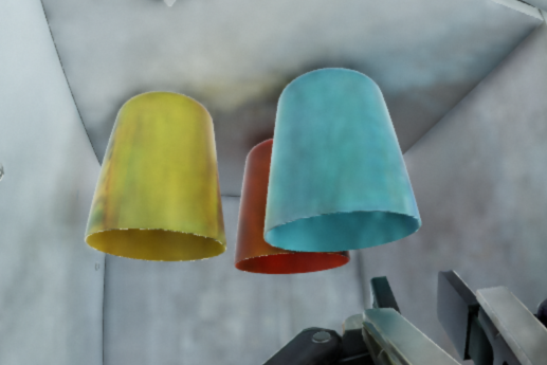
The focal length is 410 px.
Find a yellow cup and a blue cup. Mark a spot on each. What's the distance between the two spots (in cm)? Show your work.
Yellow cup: at (163, 222), depth ≈ 17.6 cm
Blue cup: at (341, 192), depth ≈ 16.8 cm
Offset across the image ≈ 8.0 cm
Depth offset = 17.6 - 16.8 = 0.8 cm
Straight-line distance = sqrt(offset across the image^2 + depth offset^2) = sqrt(8.0^2 + 0.8^2) = 8.0 cm
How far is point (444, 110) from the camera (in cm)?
25.8
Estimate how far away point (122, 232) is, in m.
0.229
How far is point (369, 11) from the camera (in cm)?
17.3
